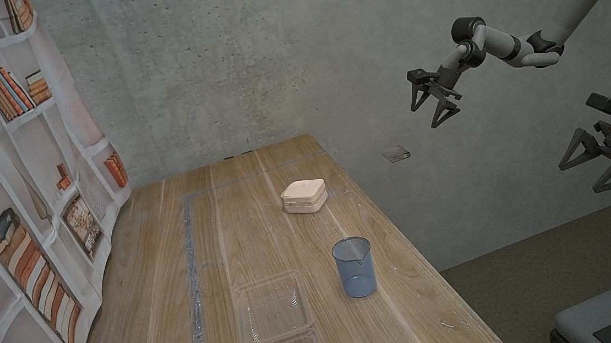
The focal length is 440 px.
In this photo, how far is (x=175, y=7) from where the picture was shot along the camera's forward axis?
1439 mm

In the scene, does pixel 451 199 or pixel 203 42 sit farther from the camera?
pixel 451 199

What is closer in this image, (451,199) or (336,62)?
(336,62)

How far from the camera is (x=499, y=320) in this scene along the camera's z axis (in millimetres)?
1768

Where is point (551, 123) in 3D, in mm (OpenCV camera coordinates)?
(1097, -212, 1955)

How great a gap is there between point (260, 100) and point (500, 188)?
3.863ft

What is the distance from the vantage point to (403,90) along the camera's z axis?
1730mm

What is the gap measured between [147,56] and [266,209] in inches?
26.70

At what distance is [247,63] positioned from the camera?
155.4cm

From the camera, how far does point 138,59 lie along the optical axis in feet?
4.813

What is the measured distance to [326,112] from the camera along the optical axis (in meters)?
1.686

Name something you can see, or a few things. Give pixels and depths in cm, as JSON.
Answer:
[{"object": "transparent measuring cup", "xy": [353, 248], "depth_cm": 86.0}, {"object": "clear clamshell container", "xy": [285, 331], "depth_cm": 80.2}, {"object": "pale jewelry box", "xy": [305, 202], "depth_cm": 114.3}]

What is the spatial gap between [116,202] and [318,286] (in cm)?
79.2

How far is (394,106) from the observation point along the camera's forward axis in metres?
1.744

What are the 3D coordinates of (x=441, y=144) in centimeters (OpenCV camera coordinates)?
(57.4, -11.5, 185.6)

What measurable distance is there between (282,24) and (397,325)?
1123mm

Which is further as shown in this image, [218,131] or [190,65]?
[218,131]

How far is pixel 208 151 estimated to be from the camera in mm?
1631
